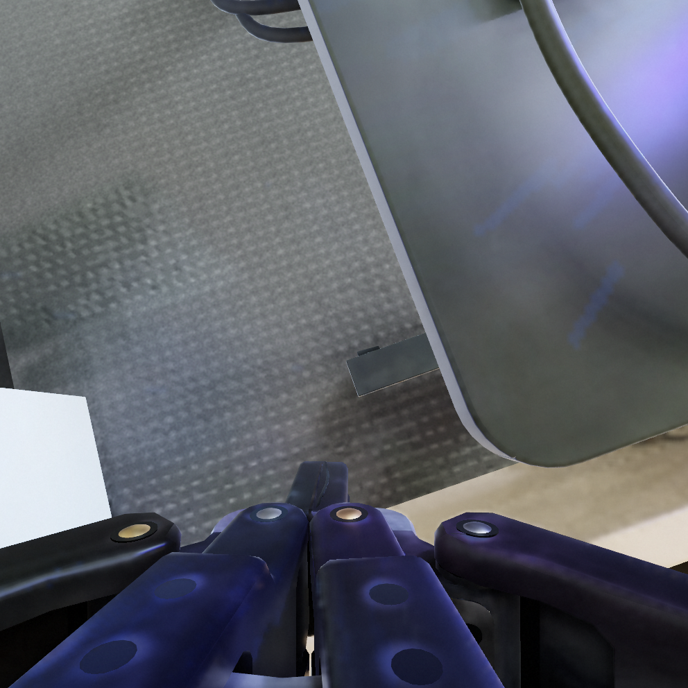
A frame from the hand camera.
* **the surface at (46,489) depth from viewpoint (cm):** 66.7
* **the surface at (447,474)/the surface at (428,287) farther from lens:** surface at (447,474)
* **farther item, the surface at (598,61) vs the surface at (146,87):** surface at (146,87)
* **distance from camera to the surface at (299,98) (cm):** 95.5
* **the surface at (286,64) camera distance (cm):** 97.1
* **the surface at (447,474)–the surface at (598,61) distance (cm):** 76.1
